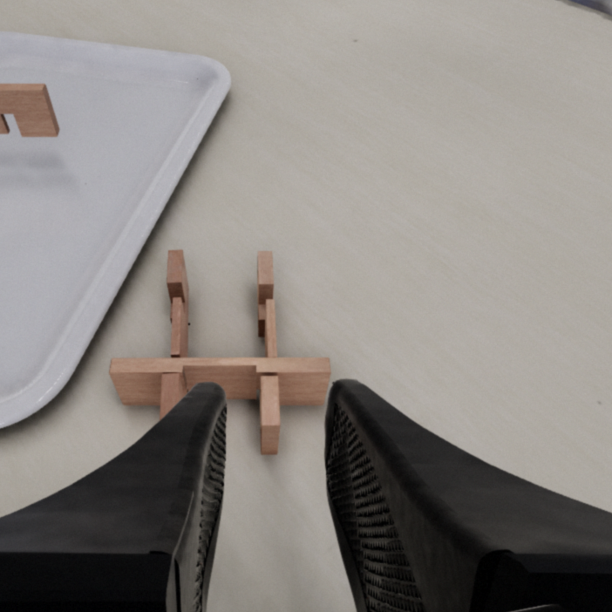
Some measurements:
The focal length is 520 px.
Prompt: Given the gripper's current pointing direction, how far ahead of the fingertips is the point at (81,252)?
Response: Close to 131 millimeters.

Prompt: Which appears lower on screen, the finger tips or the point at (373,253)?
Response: In the picture, the finger tips appear lower than the point at (373,253).

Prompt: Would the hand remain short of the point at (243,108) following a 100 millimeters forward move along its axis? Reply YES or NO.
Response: YES

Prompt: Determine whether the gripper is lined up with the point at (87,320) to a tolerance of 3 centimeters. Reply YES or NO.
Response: NO

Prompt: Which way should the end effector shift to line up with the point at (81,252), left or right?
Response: Confirmed: left.

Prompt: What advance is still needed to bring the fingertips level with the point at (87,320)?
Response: 89 millimeters.

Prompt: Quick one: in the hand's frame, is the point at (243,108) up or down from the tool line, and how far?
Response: Go 74 millimeters up.

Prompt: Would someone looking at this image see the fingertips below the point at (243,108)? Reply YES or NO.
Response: YES.

